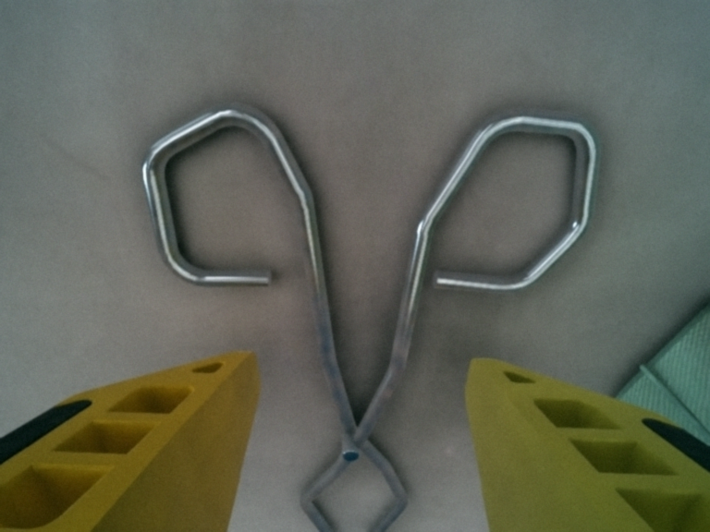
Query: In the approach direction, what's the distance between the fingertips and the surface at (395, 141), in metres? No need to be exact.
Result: About 0.02 metres.
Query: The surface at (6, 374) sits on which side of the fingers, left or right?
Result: Left.
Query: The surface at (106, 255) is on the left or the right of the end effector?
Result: Left.
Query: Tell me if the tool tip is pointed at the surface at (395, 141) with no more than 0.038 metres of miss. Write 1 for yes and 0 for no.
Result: 0
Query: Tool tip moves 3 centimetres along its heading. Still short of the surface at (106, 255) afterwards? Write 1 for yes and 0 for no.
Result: 0
